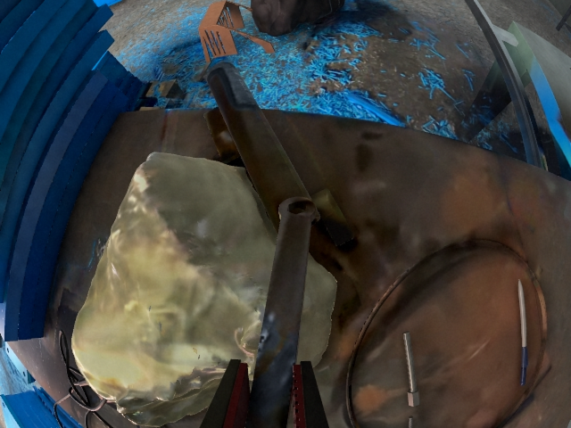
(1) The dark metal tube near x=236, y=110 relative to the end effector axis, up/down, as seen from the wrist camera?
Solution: up by 7.3 inches
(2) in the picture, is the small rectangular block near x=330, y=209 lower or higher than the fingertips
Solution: higher
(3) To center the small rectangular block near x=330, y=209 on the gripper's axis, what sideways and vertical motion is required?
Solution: right by 2.2 inches; up by 2.7 inches
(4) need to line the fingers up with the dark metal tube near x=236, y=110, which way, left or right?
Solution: left
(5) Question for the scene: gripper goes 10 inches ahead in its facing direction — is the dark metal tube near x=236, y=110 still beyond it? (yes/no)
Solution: no
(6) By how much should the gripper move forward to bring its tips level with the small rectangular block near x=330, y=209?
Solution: 6.9 inches
